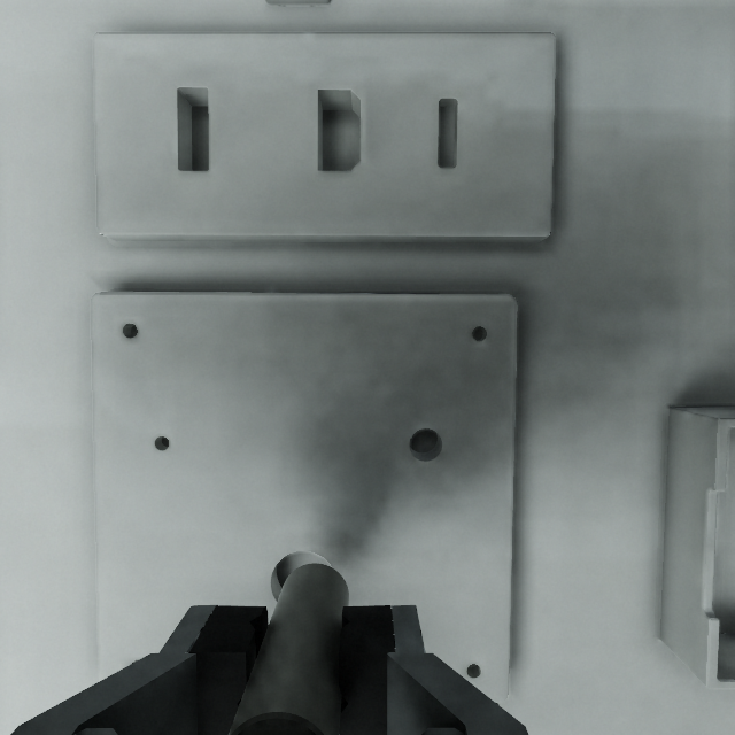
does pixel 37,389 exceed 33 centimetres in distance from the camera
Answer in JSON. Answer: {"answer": false}
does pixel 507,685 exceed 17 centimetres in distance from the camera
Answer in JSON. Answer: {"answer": false}
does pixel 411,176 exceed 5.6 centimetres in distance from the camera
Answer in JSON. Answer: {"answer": true}
